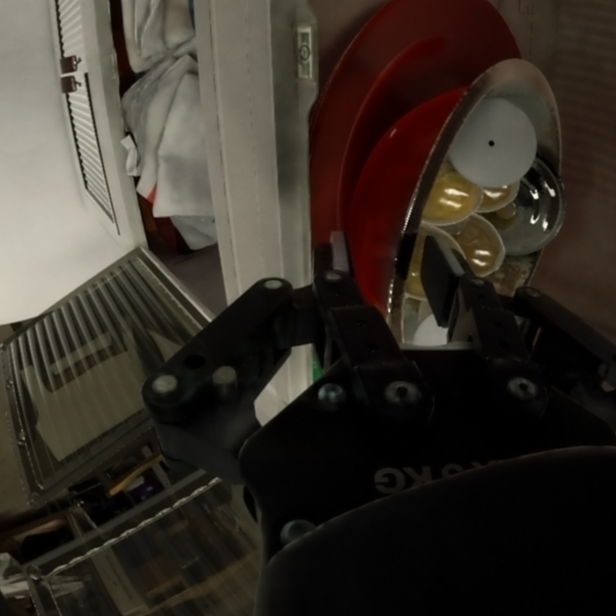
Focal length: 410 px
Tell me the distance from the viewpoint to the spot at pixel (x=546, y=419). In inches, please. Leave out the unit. 3.1
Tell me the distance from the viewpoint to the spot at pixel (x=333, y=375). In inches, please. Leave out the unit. 3.5
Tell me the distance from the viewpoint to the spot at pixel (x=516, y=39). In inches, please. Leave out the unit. 10.7
